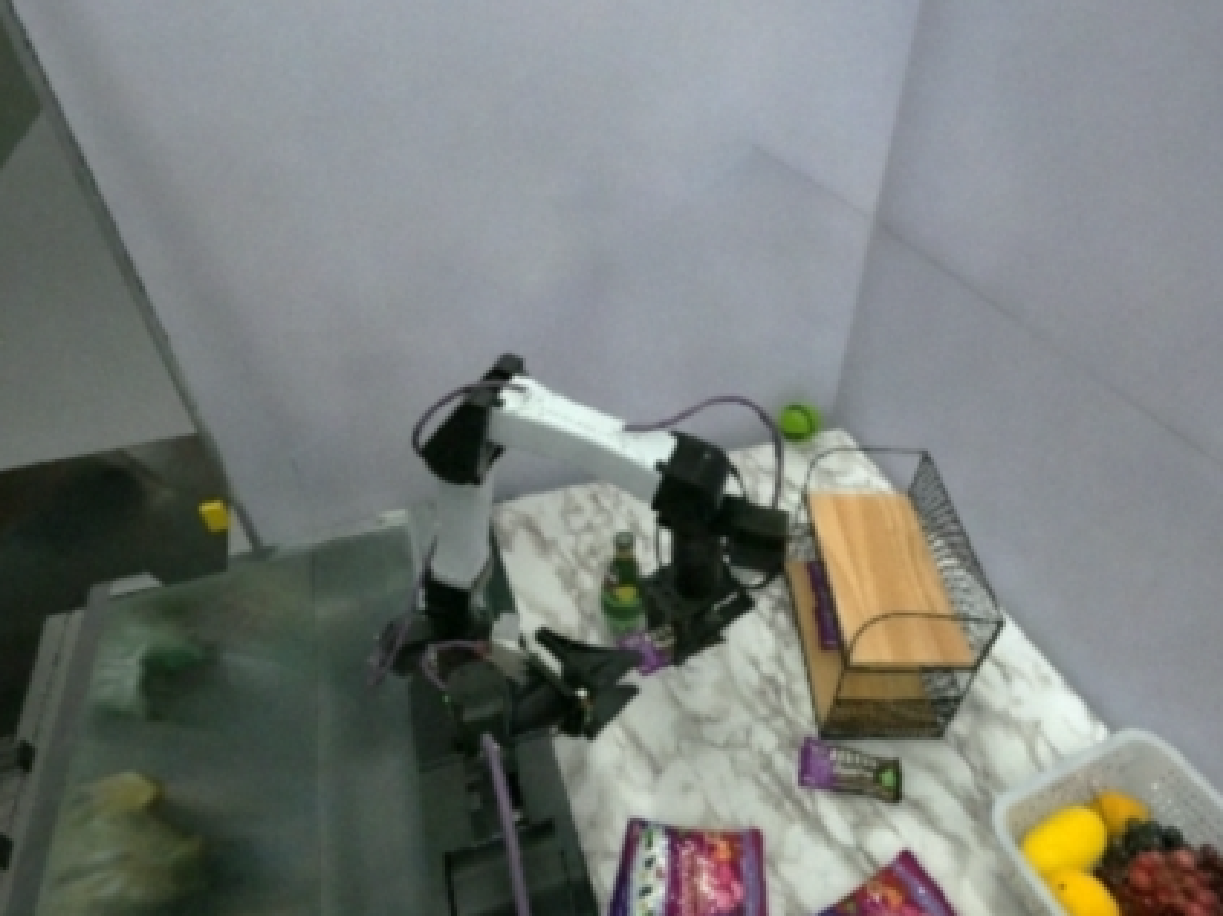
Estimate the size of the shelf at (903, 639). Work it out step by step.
Physical span ≈ 33.2 cm
Edges: (873, 494), (924, 739)
Span in pixels = √((924 - 873)² + (739 - 494)²) = 250 px
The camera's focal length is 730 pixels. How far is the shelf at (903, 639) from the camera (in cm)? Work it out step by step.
Distance = focal length × physical span / span in pixels = 730 × 33.2 / 250 = 96.9 cm
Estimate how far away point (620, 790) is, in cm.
88.4
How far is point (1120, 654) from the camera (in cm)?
94.7
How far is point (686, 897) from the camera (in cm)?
77.3
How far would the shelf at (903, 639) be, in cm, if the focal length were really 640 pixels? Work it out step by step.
Distance = focal length × physical span / span in pixels = 640 × 33.2 / 250 = 85.0 cm
